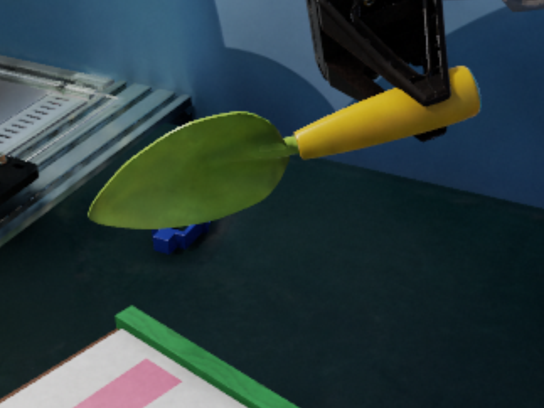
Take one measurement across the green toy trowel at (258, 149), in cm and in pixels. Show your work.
True span ≈ 20.5 cm
Edges: (87, 214), (470, 70)
Span in pixels = √((470 - 87)² + (214 - 70)²) = 409 px
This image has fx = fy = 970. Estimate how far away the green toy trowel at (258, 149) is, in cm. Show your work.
Distance = focal length · true span / span in pixels = 970 · 20.5 / 409 = 48.6 cm
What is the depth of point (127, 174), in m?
0.480
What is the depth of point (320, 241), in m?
0.761
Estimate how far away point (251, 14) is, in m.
0.905
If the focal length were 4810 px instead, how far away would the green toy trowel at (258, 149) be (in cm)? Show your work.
Distance = focal length · true span / span in pixels = 4810 · 20.5 / 409 = 241.1 cm
